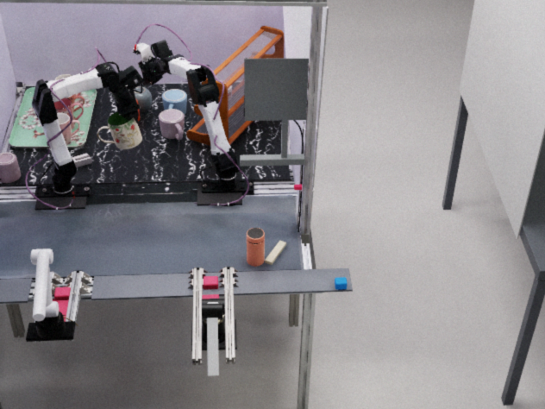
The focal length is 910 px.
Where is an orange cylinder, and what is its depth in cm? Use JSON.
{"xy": [257, 244], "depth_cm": 312.3}
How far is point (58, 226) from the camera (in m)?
3.293
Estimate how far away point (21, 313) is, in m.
3.846
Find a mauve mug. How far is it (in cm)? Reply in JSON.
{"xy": [172, 122], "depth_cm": 367.6}
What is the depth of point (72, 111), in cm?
369.0
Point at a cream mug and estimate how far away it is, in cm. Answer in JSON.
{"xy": [128, 130], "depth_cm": 338.7}
